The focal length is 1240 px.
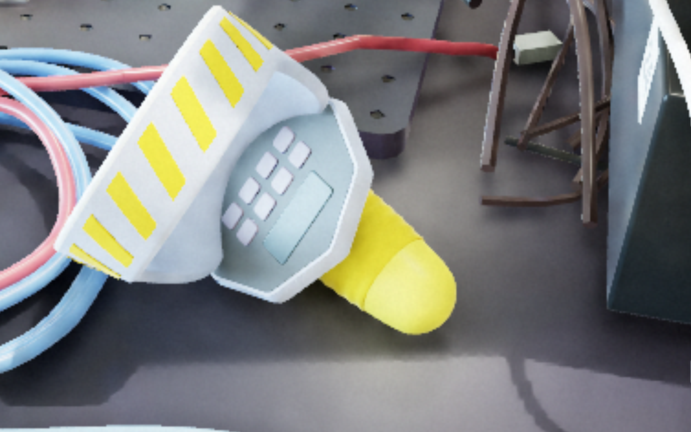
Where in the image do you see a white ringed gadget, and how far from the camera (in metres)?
(274,165), 0.411 metres

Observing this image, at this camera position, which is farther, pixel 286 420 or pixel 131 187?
pixel 286 420

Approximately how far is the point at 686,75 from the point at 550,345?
115mm

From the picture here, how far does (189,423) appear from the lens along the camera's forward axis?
37.8 cm

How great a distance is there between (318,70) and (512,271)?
4.91 inches

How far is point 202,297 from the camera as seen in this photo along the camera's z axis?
0.42 m

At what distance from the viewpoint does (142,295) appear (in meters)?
0.42

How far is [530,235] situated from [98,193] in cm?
17.7

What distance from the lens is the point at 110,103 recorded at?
1.527 feet

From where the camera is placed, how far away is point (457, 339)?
0.41 metres

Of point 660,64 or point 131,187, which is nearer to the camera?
point 131,187

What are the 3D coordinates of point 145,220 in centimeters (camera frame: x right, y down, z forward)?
(-5.5, 0.1, 34.5)

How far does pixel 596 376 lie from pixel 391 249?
79 mm

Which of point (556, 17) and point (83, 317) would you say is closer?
point (83, 317)

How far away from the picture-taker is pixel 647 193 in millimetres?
374

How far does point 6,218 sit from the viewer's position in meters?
0.44

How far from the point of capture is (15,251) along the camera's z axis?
1.410ft

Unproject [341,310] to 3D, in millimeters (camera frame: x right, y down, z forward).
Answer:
(-1, 31, 418)
